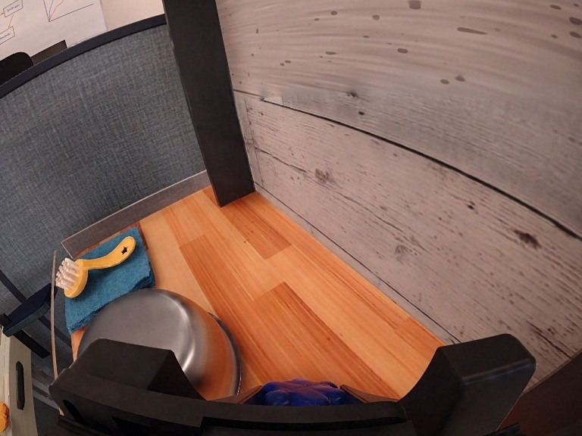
> As viewed from the wrist camera, by how much is the yellow brush located at 73,288 above or below the gripper's line? (in m)
0.005 meters up
> What's the forward offset of the yellow brush located at 73,288 from the fingertips along the tool axis? (in m)
0.077 meters
> Which way should I jog the tool to line it up with the yellow brush located at 73,288, left or right?
left
